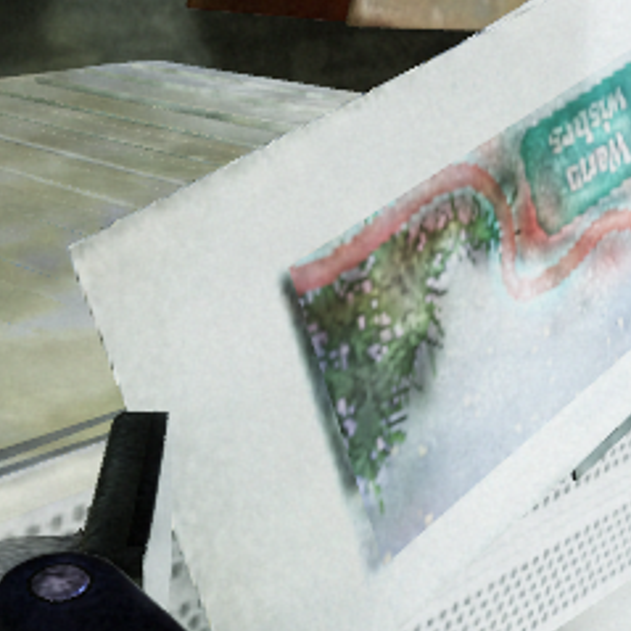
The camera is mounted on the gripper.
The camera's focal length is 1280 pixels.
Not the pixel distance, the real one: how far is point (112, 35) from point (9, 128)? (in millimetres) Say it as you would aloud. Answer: Three hundred sixty-three millimetres.
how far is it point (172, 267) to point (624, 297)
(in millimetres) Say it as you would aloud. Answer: One hundred sixty-six millimetres.
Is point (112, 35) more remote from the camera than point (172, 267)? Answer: Yes.
